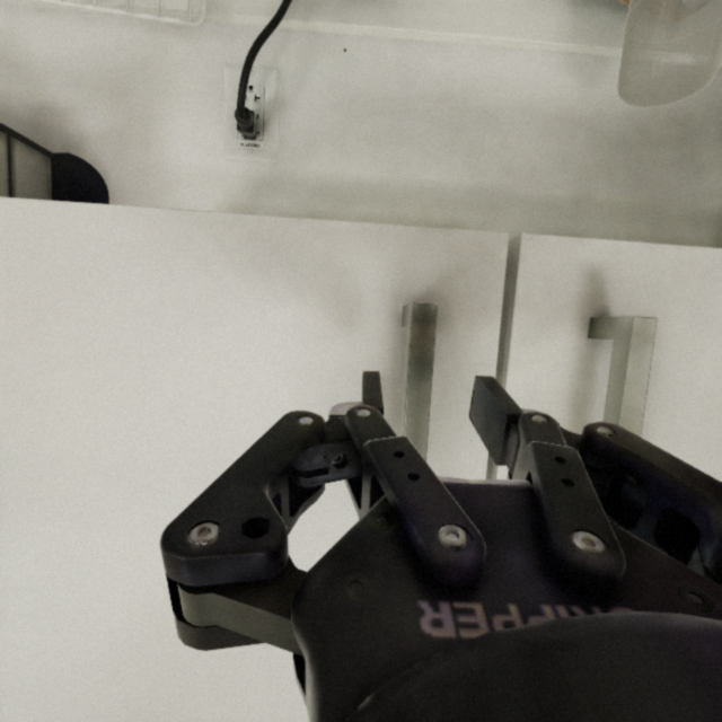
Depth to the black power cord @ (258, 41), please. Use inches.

16.4 in

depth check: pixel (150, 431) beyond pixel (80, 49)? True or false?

false

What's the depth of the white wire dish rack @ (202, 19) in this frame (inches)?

17.5 in

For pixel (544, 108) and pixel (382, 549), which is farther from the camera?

pixel (544, 108)

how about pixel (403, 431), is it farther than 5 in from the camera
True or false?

true

